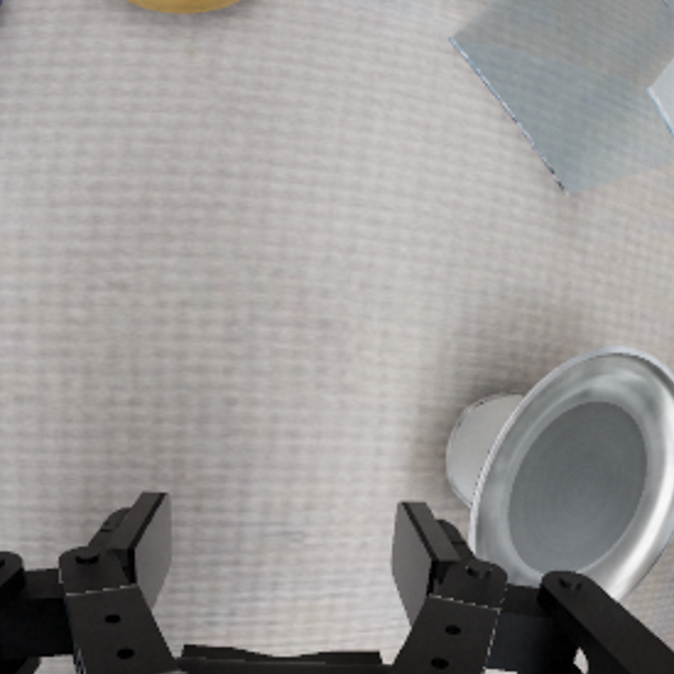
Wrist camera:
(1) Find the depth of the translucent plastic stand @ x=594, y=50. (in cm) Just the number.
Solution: 22.9
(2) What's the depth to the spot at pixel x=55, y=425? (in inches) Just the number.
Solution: 9.7
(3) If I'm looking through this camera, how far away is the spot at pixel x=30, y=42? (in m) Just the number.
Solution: 0.225
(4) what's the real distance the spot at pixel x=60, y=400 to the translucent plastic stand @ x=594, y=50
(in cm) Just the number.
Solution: 29.8
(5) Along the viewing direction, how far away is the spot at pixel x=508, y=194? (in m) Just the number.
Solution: 0.302
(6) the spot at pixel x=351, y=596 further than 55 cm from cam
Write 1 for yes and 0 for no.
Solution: 0
